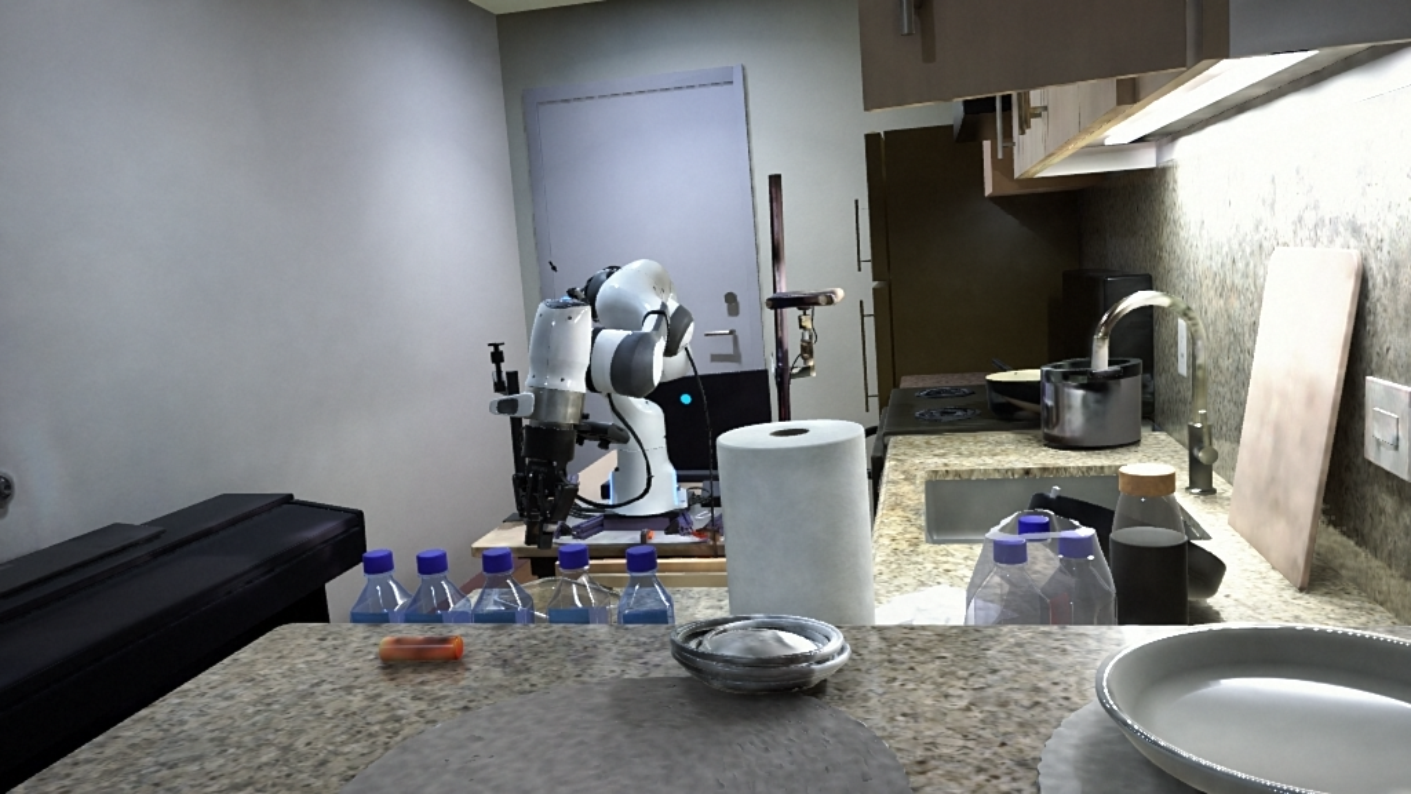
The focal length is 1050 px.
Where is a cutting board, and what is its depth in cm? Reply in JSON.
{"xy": [1273, 451], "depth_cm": 142.7}
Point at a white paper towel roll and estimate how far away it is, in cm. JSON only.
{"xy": [773, 514], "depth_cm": 97.9}
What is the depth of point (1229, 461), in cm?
182.5
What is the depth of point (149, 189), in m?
2.54
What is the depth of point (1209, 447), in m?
1.73
